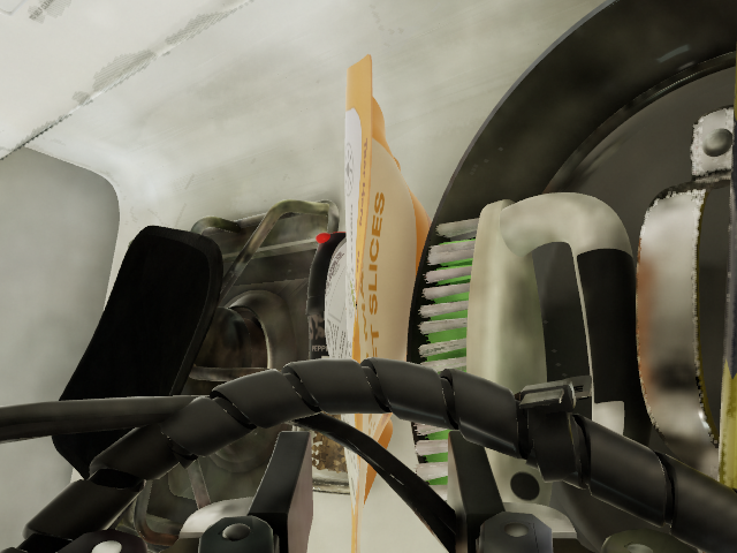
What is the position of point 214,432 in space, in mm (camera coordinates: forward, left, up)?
(135, 27, -27)

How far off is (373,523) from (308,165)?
22.6 cm

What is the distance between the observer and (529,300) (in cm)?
24.3

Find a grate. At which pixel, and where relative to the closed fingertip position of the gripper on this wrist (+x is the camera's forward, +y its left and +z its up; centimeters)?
[267, 220], offset (26.7, 6.0, 7.5)

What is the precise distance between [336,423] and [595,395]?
0.269 ft

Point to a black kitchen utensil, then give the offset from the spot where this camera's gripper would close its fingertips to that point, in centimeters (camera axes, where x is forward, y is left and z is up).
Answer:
(161, 278), offset (33.2, 13.7, 4.2)

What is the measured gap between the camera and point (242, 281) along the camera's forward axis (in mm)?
552

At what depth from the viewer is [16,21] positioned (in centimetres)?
37.3

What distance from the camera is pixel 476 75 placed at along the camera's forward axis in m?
0.375

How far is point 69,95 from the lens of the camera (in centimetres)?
42.3

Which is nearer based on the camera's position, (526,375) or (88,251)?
(526,375)

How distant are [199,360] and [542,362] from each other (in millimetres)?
322

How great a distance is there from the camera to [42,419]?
4.88 inches

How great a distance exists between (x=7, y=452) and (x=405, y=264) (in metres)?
0.489

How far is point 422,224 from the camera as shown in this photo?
28.2cm

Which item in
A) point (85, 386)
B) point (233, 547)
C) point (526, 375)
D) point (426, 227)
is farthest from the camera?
point (85, 386)

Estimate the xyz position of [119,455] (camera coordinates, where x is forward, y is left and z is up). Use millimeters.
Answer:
(131, 43, -31)

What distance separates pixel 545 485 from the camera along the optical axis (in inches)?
8.86

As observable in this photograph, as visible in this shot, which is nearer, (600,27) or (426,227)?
(600,27)
